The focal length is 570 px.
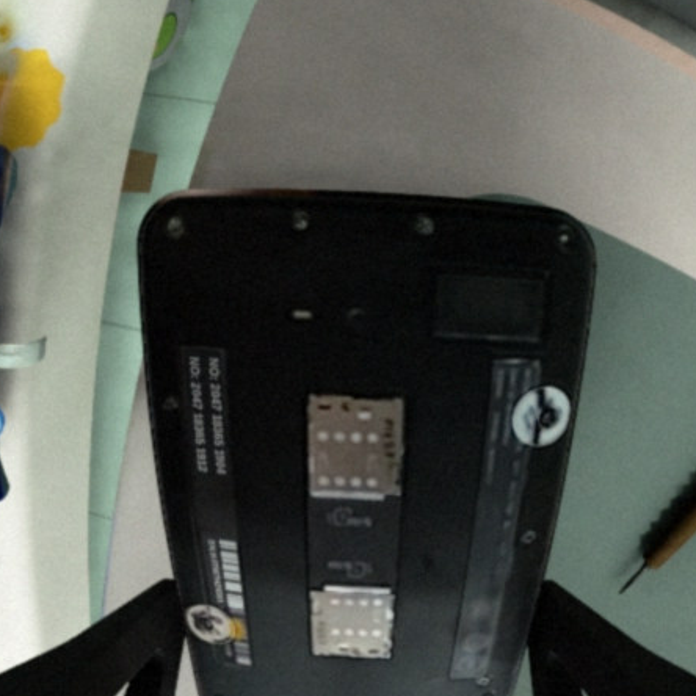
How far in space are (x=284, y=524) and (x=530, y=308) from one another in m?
0.052

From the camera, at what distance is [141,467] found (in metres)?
0.139

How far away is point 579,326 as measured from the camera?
8.2 centimetres

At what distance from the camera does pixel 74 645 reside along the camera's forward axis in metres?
0.070

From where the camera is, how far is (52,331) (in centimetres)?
33.3

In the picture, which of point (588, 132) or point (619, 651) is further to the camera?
point (588, 132)

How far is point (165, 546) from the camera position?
145 mm

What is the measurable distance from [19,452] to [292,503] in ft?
1.010

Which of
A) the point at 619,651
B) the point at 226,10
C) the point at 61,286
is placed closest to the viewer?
the point at 619,651

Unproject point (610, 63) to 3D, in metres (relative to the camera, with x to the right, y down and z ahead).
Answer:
(0.059, -0.067, 0.111)

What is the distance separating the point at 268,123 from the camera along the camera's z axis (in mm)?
119

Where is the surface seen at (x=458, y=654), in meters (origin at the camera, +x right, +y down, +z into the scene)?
(0.021, 0.058, 0.096)

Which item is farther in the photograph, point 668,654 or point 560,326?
point 668,654

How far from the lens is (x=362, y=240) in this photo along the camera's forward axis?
0.259 feet

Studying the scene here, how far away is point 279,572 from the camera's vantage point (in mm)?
93

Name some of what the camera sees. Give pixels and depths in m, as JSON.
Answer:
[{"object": "black disassembled smartphone", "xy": [300, 489], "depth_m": 0.088}]
